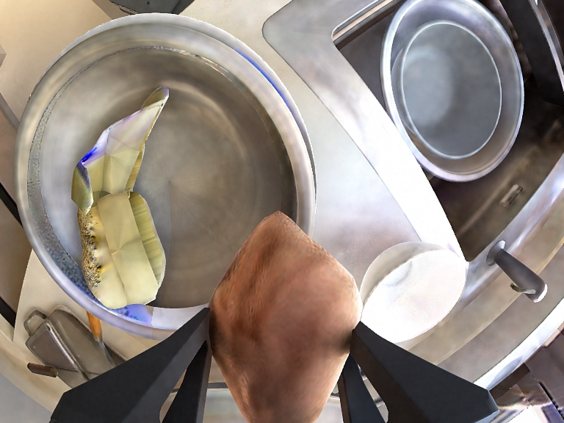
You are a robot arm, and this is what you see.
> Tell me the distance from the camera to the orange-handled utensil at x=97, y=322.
286 mm
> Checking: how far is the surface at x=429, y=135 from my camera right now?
438 mm
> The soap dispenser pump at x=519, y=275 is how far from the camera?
257 mm
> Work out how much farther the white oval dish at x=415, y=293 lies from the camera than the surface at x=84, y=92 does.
147 mm
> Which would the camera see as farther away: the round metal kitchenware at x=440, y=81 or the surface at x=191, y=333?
the round metal kitchenware at x=440, y=81
